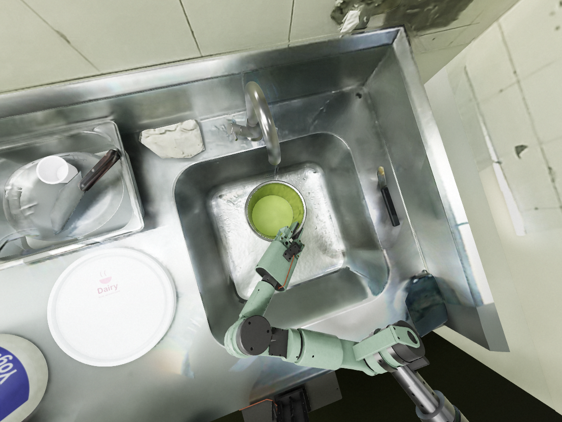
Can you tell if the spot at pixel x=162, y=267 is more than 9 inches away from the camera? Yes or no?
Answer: yes
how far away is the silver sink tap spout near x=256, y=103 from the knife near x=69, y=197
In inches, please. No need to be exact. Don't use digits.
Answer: twenty inches
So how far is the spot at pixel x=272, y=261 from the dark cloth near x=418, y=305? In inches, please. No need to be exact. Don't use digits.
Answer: sixteen inches
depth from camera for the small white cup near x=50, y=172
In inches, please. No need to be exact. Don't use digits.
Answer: nineteen inches
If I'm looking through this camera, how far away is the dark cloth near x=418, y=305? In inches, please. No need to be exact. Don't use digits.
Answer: twenty inches
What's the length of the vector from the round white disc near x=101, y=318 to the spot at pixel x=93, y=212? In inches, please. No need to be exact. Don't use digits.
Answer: ten inches
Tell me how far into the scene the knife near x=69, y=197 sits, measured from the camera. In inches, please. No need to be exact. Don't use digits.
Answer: nineteen inches
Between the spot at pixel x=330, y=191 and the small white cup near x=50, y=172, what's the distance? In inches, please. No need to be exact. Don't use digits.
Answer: thirty-two inches
